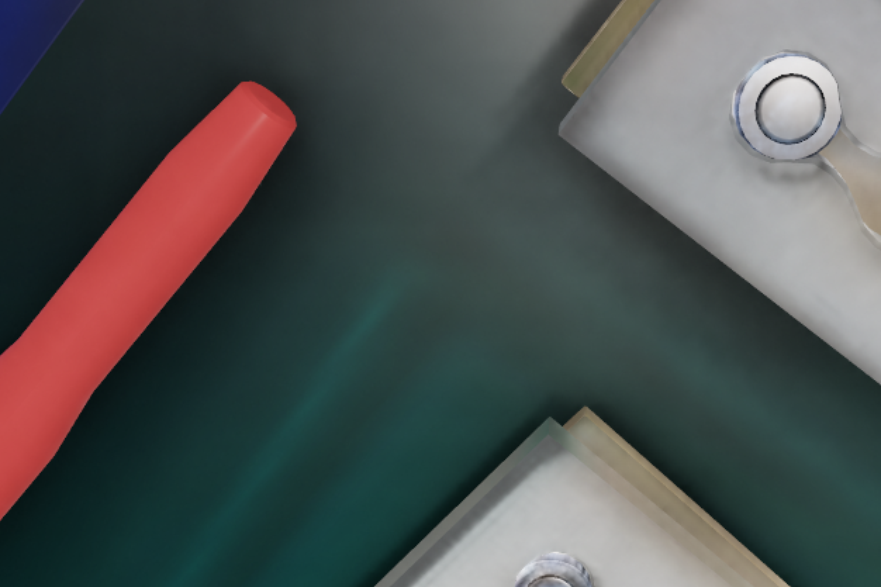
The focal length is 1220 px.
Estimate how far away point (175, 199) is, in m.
0.15
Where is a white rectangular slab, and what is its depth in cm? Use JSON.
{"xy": [587, 487], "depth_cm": 17.3}
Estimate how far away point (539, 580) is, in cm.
17.8
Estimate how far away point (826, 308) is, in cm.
14.7
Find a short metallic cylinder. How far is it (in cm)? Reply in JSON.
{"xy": [795, 96], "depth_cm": 13.6}
